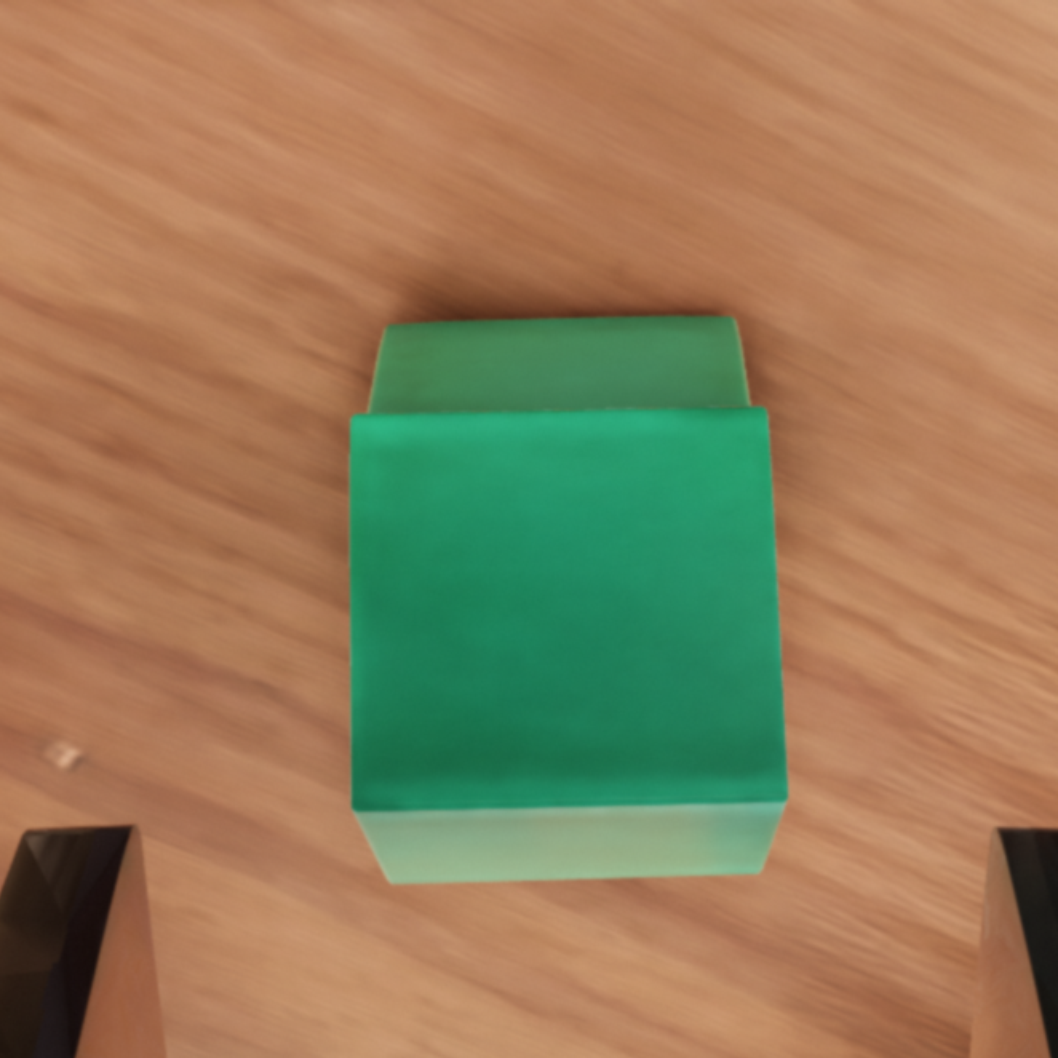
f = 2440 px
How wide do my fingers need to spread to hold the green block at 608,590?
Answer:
Just about 0.029m.
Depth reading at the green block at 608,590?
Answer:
The green block at 608,590 sits about 0.166m away.
